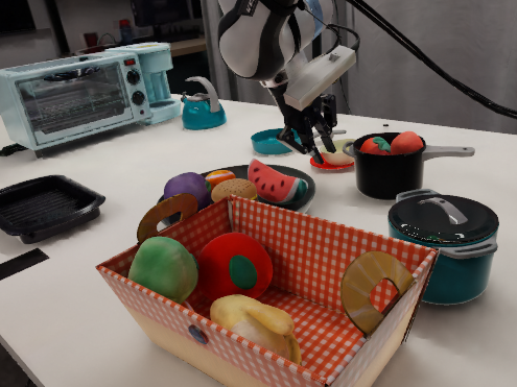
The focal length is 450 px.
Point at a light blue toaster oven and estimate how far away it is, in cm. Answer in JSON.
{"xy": [51, 90], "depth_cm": 105.0}
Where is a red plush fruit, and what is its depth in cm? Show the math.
Location: (222, 258)
Endpoints: (199, 268), (271, 264)
Size in the image = sqrt((271 - 199)^2 + (268 - 264)^2) = 72 px
Actual size ≈ 7.4 cm
Distance = focal length * actual size / size in the image = 450 * 7.4 / 72 = 46.2 cm
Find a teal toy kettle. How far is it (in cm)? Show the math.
Location: (191, 111)
Endpoints: (183, 104), (220, 102)
Size in the image = sqrt((220 - 183)^2 + (104 - 102)^2) = 37 px
Actual size ≈ 10.0 cm
Distance = focal length * actual size / size in the image = 450 * 10.0 / 37 = 121.6 cm
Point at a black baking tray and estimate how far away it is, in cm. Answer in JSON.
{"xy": [38, 214], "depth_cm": 77.7}
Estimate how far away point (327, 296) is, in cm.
47.2
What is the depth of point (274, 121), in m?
1.199
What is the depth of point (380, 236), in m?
0.422
